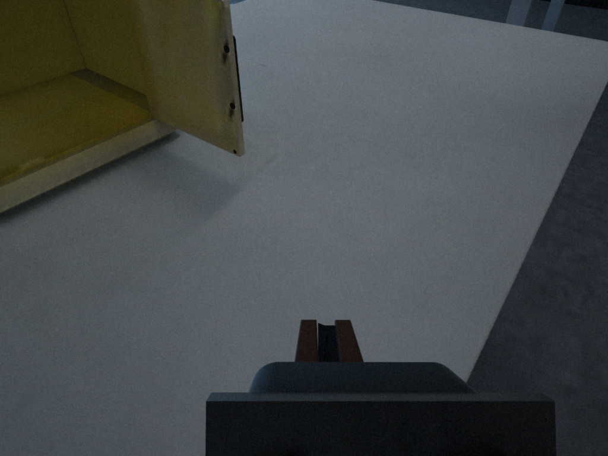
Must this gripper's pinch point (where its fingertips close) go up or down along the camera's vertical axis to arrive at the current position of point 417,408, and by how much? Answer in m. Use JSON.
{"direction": "up", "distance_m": 0.024}

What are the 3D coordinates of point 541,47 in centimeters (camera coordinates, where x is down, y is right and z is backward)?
(-29.5, 39.0, -71.2)

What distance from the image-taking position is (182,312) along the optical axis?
0.31 metres

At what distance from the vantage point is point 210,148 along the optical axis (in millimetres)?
472

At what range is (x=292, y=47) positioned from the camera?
28.05 inches

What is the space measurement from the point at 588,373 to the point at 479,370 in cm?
28.9

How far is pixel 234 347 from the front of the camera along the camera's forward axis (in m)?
0.28

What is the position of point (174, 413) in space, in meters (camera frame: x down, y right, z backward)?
(0.107, -0.075, -0.251)

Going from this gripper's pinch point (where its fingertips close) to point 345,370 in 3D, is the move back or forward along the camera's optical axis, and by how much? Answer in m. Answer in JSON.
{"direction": "back", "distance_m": 0.075}

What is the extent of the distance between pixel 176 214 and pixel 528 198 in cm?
32.5

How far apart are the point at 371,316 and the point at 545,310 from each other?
123.2 centimetres

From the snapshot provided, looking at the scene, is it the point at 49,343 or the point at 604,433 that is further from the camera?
the point at 604,433

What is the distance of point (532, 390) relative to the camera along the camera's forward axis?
3.666 feet

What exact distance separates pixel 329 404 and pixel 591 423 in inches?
51.93

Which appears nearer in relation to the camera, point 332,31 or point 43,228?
point 43,228

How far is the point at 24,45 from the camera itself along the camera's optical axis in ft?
1.63

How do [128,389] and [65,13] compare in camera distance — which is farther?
[65,13]

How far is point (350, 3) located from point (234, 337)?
838 mm

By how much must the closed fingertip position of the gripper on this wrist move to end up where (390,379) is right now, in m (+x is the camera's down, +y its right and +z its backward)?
(-0.022, 0.003, 0.078)

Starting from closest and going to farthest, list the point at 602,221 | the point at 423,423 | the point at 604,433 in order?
the point at 423,423
the point at 604,433
the point at 602,221

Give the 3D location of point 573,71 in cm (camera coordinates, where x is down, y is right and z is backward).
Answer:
(-22.9, 39.5, -63.6)

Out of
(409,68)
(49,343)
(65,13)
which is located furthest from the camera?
(409,68)

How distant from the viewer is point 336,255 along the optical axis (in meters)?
0.35

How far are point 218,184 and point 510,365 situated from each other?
3.510ft

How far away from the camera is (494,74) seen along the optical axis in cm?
62.7

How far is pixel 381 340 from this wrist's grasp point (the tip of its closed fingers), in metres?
0.18

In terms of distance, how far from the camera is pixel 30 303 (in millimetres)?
312
